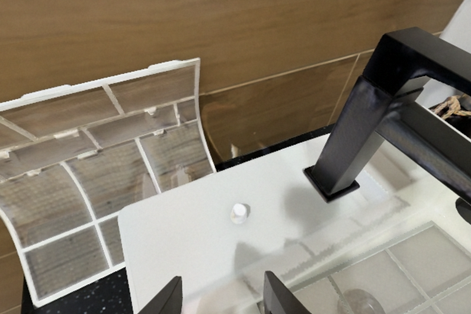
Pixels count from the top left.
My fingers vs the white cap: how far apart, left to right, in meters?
Right: 0.010 m.
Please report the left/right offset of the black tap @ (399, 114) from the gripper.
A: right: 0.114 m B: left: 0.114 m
A
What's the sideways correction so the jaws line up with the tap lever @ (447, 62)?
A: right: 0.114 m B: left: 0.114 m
A
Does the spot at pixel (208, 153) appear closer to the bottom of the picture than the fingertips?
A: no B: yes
A
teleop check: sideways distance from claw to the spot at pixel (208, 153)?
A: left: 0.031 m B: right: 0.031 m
A
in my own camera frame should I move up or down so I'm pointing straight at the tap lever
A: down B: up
B
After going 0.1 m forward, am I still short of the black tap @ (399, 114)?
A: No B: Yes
A
